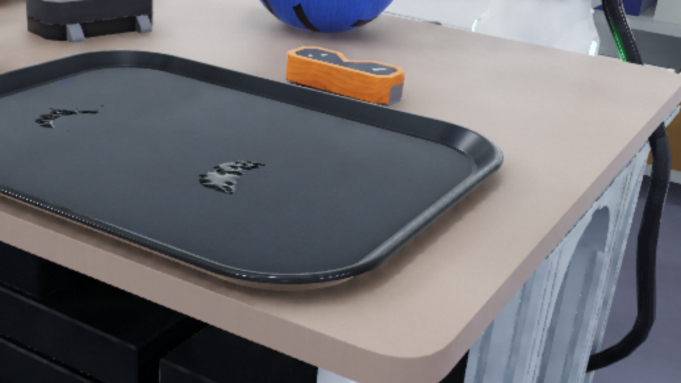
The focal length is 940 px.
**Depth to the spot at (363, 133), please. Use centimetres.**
63.8 centimetres

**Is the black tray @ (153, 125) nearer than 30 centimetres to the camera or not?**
No

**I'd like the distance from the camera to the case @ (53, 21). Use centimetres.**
79.0 centimetres

